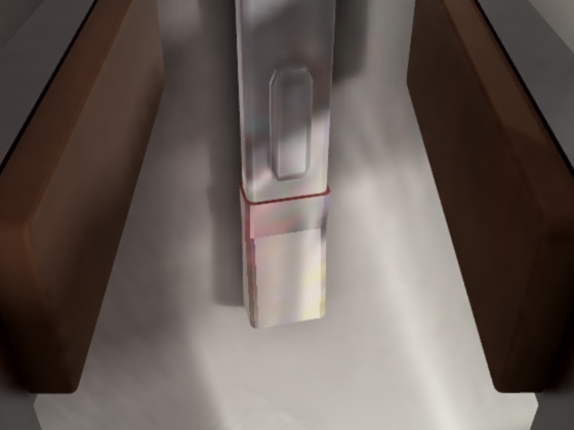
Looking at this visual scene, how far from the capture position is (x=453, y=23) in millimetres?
61

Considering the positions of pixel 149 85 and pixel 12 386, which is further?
pixel 149 85

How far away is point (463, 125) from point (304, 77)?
0.04 metres

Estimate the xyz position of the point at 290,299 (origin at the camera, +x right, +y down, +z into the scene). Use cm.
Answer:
(0.1, 1.4, 11.5)

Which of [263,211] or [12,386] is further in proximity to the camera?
[263,211]

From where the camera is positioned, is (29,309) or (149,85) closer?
(29,309)

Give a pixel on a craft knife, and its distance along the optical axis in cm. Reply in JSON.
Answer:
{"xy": [285, 60], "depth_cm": 9.0}

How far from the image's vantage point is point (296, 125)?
0.309 ft

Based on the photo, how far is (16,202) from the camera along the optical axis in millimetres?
41

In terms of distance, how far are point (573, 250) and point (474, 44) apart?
24mm

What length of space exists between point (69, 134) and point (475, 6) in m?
0.04

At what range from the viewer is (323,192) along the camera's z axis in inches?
4.12

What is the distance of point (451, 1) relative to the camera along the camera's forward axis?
65 millimetres

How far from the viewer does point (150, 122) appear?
2.93 inches

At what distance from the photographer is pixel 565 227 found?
0.129 feet

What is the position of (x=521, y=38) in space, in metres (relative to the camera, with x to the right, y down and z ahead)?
(0.019, -0.014, 0.057)

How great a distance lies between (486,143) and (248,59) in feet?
0.15

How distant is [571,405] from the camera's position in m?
0.04
